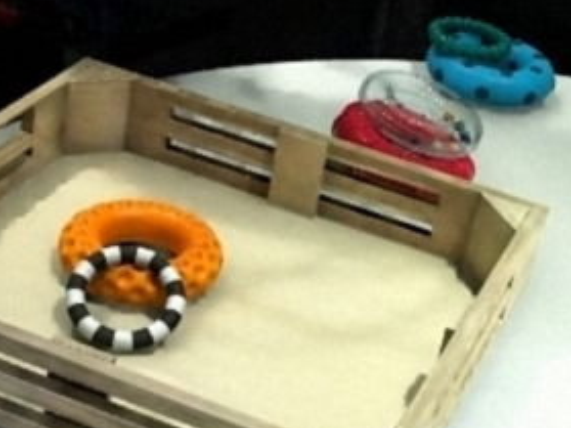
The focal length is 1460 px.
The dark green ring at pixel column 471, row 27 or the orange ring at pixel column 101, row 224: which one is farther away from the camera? dark green ring
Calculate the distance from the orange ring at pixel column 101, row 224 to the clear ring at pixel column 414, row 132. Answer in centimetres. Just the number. 21.0
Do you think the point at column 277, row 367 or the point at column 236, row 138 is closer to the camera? point at column 277, row 367
